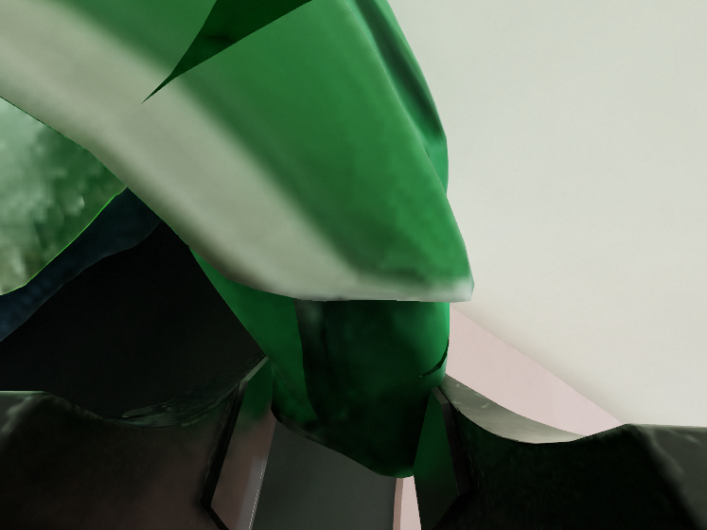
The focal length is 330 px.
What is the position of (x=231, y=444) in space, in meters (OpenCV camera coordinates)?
(-0.029, 0.043, 0.078)

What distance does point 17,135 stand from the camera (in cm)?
8.4

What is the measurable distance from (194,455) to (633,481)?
0.229 feet

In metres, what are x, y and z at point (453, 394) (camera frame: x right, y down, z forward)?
(0.027, 0.035, 0.088)

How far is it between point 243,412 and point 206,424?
0.017 m

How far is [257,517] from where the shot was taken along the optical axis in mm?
148

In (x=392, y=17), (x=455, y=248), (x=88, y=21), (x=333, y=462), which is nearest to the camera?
(x=88, y=21)

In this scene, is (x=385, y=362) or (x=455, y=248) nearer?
(x=455, y=248)

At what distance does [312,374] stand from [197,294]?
13.5cm

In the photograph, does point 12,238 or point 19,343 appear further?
point 19,343

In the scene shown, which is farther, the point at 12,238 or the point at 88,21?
the point at 12,238

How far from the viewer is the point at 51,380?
13.1 centimetres

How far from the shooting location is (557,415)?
0.308 metres

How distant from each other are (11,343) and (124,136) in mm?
160

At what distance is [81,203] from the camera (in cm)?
9.2

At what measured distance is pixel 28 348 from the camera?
13.1cm

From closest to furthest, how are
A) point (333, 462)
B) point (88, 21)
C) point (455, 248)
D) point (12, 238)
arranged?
point (88, 21), point (455, 248), point (12, 238), point (333, 462)

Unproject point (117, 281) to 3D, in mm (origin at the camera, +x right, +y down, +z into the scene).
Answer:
(-117, 8, 161)

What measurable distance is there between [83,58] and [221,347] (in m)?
0.166

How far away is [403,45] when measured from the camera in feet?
0.353

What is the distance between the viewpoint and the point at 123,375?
145mm

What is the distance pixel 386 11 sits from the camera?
0.105 metres

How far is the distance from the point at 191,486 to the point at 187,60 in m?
0.160
